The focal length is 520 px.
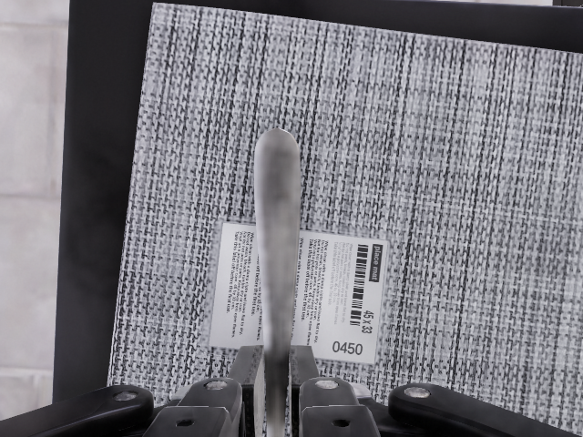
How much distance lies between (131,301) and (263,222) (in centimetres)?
6.8

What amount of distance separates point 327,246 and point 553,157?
88 mm

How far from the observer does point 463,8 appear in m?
0.191

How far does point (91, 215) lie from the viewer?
0.630ft

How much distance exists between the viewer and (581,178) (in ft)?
0.622

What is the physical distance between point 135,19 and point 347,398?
0.508 ft

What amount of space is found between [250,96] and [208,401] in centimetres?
11.8

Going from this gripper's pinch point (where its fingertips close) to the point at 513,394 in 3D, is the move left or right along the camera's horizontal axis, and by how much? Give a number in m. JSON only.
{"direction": "right", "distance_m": 0.085}

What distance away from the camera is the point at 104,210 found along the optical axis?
192mm

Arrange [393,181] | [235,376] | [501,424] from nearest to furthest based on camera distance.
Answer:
[501,424]
[235,376]
[393,181]

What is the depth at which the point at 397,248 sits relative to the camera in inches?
7.48

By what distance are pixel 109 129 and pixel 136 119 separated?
1.0 centimetres

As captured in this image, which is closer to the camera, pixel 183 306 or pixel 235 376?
pixel 235 376

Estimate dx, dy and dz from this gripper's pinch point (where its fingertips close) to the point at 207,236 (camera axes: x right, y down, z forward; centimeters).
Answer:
(-2.6, -4.2, 3.3)

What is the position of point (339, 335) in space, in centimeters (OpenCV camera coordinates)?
(1.7, 4.2, 19.0)

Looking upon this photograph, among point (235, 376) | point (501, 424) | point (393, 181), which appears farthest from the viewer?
point (393, 181)

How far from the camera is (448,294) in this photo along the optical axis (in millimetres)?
190

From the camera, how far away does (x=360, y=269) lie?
19.0cm

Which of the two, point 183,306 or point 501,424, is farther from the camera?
point 183,306

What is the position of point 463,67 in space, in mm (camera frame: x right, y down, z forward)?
(62, -54, 189)

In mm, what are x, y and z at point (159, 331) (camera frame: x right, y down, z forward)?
(-48, 41, 191)

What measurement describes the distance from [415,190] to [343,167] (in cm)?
2.7

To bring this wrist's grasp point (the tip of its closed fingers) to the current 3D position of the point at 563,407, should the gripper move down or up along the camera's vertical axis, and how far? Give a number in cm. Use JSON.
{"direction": "down", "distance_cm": 2.0}

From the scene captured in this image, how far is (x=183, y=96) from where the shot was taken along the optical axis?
0.189m

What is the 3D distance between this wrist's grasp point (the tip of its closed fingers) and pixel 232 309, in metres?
0.040

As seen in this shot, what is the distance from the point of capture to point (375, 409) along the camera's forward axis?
4.47 inches

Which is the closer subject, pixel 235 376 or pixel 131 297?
pixel 235 376
